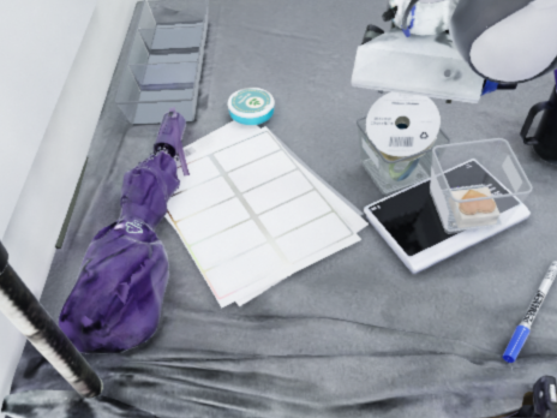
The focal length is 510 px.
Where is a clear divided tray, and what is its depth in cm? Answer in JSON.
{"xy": [162, 46], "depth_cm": 96.2}
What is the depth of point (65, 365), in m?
0.517
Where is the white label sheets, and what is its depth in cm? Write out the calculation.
Location: (228, 207)
Opposite edges: (183, 243), (309, 180)
Span in the image = sqrt((309 - 183)^2 + (243 - 180)^2) = 141 px
Real span: about 21.0 cm
Depth = focal length * real span / span in the image = 510 * 21.0 / 141 = 76.0 cm
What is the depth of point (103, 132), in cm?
86.0
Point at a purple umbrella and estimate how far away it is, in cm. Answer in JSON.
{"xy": [112, 275], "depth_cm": 57.7}
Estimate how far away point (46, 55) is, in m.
0.663
